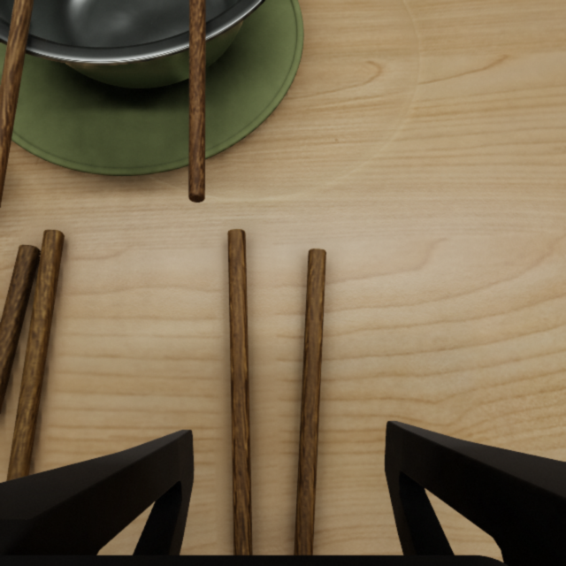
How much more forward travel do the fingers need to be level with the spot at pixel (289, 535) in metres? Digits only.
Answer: 0.029
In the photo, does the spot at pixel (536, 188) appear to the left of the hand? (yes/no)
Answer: no
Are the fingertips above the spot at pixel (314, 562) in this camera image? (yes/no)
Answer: yes
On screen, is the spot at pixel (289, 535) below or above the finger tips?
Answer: below
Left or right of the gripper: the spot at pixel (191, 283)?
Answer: left
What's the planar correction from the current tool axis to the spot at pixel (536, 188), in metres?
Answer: right: 0.111, up: 0.068
